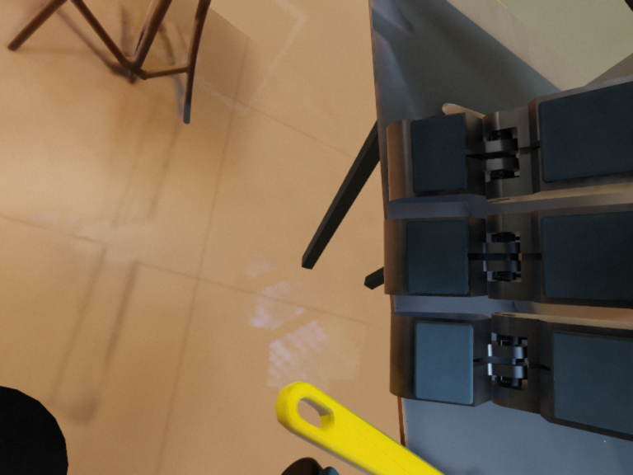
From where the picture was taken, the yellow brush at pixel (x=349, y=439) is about 126 mm away.
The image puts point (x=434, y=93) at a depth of 295 mm.
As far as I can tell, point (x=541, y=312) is 216 mm from the camera.
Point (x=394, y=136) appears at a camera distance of 126 mm.
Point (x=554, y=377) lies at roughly 104 mm from the camera.
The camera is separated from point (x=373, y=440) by 131 mm.
